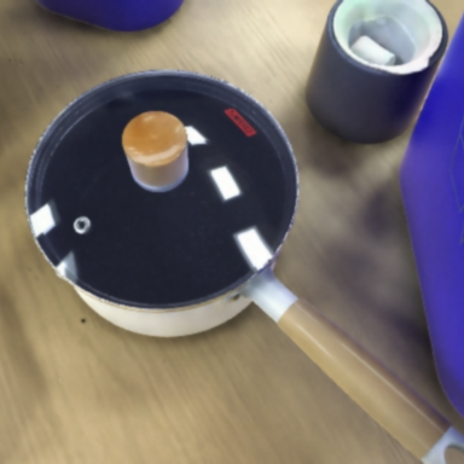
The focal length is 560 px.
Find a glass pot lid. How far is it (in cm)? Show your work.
Pixel: (128, 174)
Opposite edges: (24, 191), (298, 191)
Apparent size = 298 - 24 = 274 px
Physical size ≈ 17.0 cm
Distance from the camera = focal length × physical size / apparent size = 560 × 17.0 / 274 = 34.7 cm
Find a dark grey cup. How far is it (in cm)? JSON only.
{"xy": [383, 117], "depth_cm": 42.4}
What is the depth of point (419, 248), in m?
0.391
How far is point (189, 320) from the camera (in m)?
0.353
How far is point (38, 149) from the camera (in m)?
0.360
